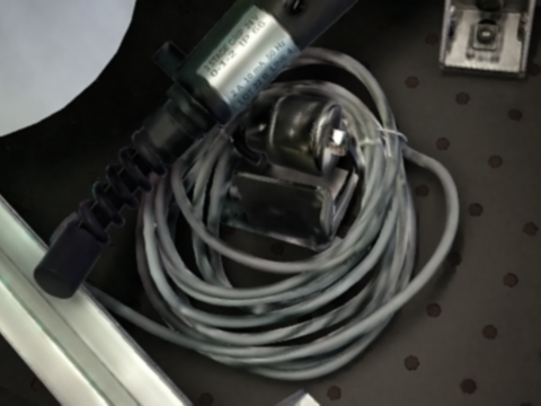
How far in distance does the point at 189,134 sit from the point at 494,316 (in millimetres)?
154

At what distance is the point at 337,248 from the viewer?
1.374ft

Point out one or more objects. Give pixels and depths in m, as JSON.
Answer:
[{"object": "coiled grey cable", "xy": [381, 178], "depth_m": 0.429}, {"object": "black cylinder", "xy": [211, 85], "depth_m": 0.425}]

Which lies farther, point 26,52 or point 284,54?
point 284,54

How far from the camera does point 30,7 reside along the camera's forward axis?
1.269 feet

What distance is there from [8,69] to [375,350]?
0.197 meters

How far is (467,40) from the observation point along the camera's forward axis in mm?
469

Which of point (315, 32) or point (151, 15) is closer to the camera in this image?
point (315, 32)

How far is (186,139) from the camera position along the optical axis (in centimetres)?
42.6

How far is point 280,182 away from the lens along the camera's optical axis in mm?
398

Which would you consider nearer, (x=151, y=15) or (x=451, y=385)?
(x=451, y=385)

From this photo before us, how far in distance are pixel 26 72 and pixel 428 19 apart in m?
0.200

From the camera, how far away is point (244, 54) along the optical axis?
1.388ft

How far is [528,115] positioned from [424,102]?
4.8cm

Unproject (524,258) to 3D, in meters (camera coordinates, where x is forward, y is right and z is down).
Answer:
(0.434, 0.112, 0.025)

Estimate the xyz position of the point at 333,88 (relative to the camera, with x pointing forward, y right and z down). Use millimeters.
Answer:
(457, 29, -53)

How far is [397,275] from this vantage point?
1.397 ft

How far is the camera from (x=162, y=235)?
43.5 cm
